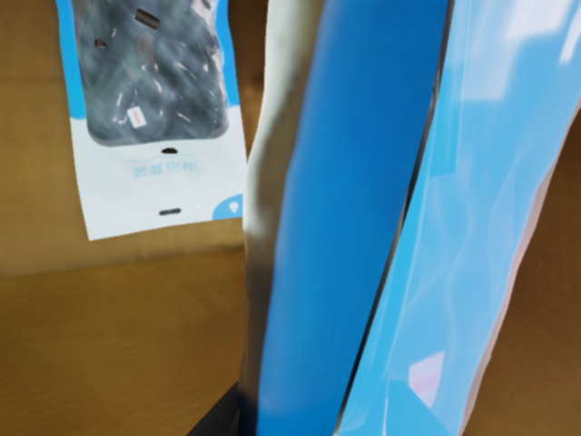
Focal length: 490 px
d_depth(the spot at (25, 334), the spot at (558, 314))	177 millimetres
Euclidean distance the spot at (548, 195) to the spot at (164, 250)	416 millimetres
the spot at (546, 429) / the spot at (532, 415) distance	11 millimetres
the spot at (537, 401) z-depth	280 millimetres
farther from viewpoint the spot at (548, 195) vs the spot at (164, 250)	the spot at (164, 250)
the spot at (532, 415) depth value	284 millimetres
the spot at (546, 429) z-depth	275 millimetres
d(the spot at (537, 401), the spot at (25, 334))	411 millimetres
